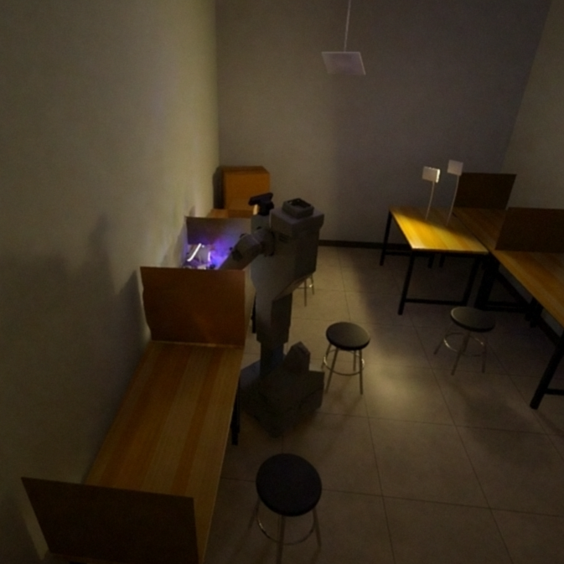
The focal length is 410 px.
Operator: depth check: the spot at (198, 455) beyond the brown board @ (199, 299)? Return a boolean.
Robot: False
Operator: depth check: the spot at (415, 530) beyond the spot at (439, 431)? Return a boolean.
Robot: False
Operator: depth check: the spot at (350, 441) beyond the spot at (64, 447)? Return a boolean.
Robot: True
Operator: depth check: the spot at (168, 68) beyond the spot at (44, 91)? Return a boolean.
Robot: True
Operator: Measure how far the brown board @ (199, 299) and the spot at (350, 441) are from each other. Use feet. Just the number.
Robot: 4.7
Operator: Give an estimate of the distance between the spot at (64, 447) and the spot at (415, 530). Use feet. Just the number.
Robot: 6.2
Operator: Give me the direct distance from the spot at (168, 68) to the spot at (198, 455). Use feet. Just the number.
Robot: 7.7
